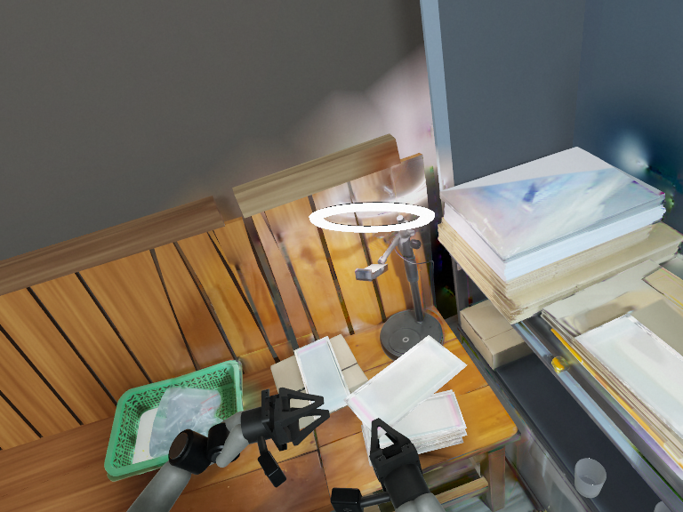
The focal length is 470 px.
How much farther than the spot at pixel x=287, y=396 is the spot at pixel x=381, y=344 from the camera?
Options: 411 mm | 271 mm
411 mm
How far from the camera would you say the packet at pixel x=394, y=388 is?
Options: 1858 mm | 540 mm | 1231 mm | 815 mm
815 mm
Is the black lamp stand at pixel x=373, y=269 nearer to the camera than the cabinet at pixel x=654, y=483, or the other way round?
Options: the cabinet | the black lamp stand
the cabinet
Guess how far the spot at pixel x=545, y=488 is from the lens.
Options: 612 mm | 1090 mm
1090 mm
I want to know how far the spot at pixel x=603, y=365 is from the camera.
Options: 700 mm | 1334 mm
700 mm
